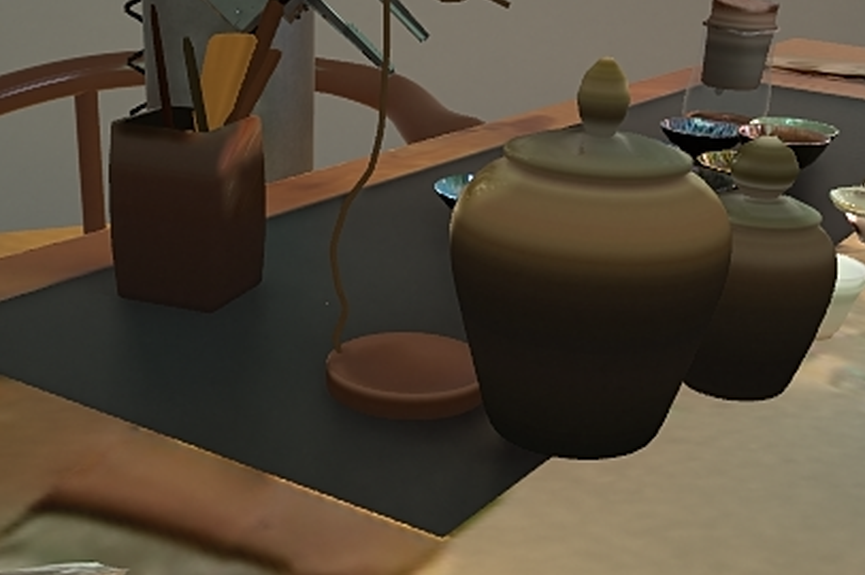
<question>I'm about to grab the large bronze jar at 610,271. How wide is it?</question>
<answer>About 11.3cm</answer>
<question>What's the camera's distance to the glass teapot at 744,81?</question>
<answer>About 128.9cm</answer>
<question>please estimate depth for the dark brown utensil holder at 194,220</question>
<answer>About 70.6cm</answer>
